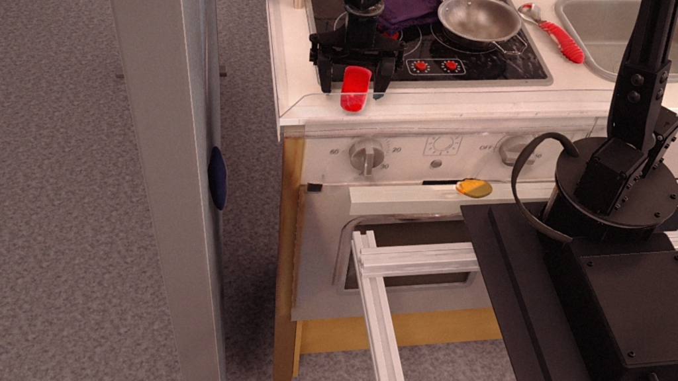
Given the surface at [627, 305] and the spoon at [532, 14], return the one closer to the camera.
The surface at [627, 305].

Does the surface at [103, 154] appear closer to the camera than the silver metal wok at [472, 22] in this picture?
No.

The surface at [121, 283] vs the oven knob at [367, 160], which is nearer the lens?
The oven knob at [367, 160].

